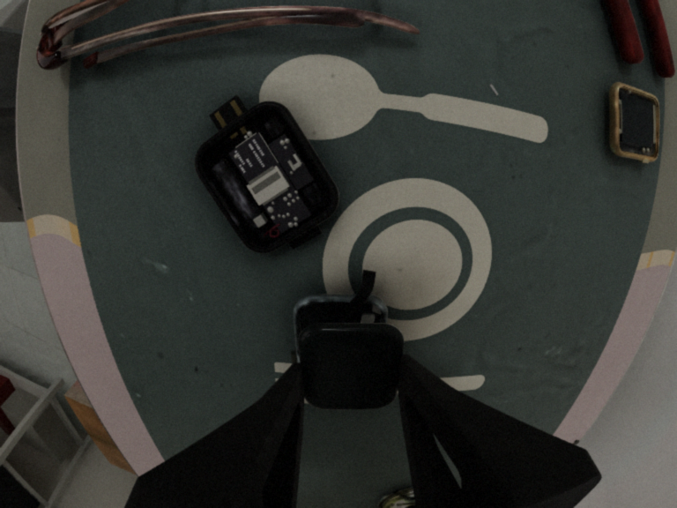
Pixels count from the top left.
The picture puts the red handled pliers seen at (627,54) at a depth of 7.9 centimetres.
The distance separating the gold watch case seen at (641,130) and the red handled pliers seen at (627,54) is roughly 3.8 centimetres.
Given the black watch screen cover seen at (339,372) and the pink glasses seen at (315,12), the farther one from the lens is the black watch screen cover.
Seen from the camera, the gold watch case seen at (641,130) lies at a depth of 9.3 centimetres.
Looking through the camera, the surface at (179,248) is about 12.1 centimetres away.
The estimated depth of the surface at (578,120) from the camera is 10.1 centimetres.
